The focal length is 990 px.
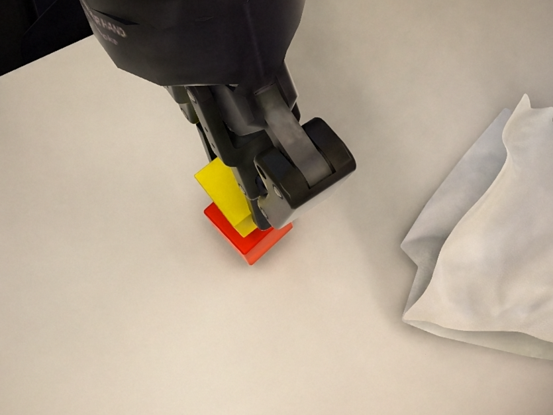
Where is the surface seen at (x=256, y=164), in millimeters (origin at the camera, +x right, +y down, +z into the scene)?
(-7, -15, 337)

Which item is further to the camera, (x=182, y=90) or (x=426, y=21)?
(x=426, y=21)

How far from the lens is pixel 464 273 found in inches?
18.21

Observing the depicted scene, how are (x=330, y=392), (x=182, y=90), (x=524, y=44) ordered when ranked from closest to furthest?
(x=182, y=90)
(x=330, y=392)
(x=524, y=44)

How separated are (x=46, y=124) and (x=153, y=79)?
221mm

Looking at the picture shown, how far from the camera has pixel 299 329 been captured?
0.49 meters

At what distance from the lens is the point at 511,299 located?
452 millimetres

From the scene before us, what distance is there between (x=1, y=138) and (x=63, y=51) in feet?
0.19

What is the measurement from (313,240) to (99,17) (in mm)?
223

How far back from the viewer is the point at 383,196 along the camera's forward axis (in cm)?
49.9

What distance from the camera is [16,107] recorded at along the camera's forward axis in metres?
0.53

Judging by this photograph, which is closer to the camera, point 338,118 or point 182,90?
point 182,90

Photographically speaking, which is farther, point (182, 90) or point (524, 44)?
point (524, 44)

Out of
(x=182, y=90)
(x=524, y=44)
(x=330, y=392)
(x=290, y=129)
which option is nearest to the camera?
(x=290, y=129)

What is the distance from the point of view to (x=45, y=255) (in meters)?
0.51

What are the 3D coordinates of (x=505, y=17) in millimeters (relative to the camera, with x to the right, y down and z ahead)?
(118, -97, 514)

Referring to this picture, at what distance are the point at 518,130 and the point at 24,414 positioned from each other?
10.72 inches

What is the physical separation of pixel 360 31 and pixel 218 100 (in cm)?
19.2

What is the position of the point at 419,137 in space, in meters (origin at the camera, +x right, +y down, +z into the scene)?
(0.072, -0.035, 0.504)

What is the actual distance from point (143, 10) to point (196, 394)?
0.25 metres

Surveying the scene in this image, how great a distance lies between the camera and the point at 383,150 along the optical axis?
0.50 m

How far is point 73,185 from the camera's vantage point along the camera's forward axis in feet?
1.68

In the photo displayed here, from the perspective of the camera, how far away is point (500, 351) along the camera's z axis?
47.7 cm
